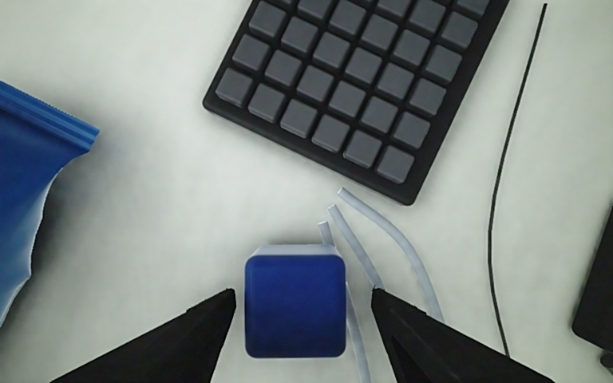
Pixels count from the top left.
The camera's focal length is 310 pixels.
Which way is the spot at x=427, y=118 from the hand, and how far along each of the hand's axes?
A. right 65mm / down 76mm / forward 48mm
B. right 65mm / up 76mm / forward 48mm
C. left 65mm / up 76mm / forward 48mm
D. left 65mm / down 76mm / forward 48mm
B

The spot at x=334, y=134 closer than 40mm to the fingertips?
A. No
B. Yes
A

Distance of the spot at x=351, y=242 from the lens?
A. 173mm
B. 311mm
A

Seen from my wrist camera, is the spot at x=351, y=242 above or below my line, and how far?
up 11mm

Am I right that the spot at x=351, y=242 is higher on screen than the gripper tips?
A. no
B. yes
B

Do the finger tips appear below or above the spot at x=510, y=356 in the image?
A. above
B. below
A

